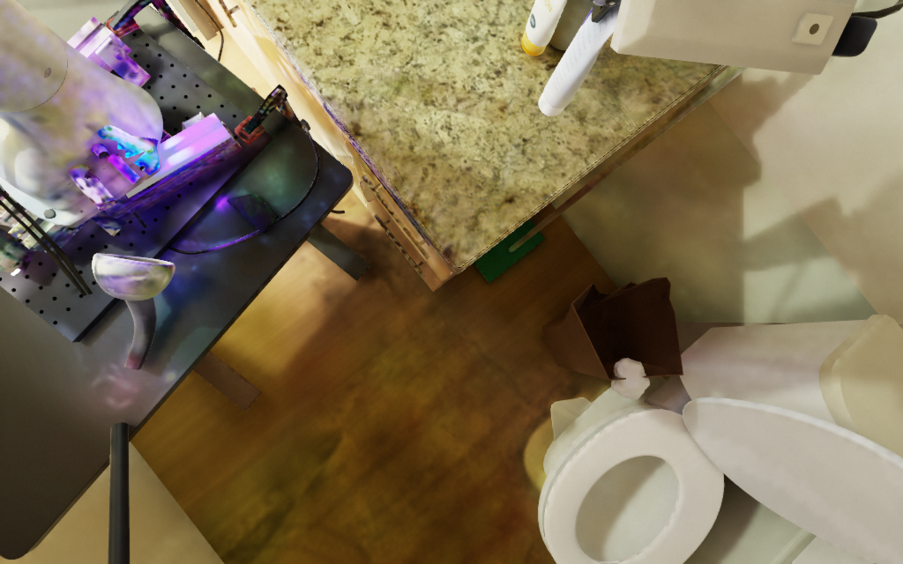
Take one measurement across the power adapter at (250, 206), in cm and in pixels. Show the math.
Real span ~ 6.6 cm
Edges: (239, 196), (271, 224)
Apparent span = sqrt((271 - 239)**2 + (224 - 196)**2) = 43 px
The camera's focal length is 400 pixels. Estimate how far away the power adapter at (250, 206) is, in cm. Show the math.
Distance = focal length * real span / apparent span = 400 * 6.6 / 43 = 61.4 cm
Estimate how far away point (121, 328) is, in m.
0.603
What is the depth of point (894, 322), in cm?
68.6
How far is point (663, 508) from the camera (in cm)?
112.3
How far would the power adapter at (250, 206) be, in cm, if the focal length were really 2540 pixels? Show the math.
Distance = focal length * real span / apparent span = 2540 * 6.6 / 43 = 389.9 cm
